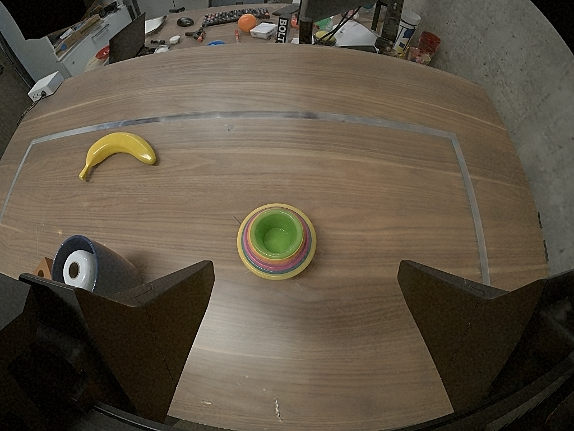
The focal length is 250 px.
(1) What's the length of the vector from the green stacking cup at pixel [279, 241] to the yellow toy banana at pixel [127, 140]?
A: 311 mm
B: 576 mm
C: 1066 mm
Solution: A
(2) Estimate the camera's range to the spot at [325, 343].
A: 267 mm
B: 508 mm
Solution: A
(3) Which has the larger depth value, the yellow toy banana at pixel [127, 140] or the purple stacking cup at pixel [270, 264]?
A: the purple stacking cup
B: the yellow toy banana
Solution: B
